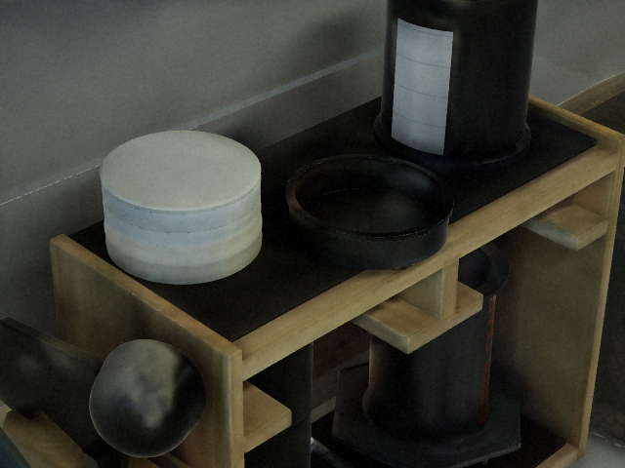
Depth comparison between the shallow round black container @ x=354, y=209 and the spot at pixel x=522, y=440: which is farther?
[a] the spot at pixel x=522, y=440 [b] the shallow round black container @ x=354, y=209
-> [a]
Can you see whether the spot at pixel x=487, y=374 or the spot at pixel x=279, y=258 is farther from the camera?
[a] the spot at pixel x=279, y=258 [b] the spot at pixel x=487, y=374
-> [b]
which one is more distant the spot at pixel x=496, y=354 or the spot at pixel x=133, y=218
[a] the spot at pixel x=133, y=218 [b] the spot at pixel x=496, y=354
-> [b]
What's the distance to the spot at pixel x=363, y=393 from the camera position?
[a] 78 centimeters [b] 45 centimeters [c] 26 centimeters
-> [a]
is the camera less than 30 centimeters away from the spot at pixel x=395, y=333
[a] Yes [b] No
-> [b]
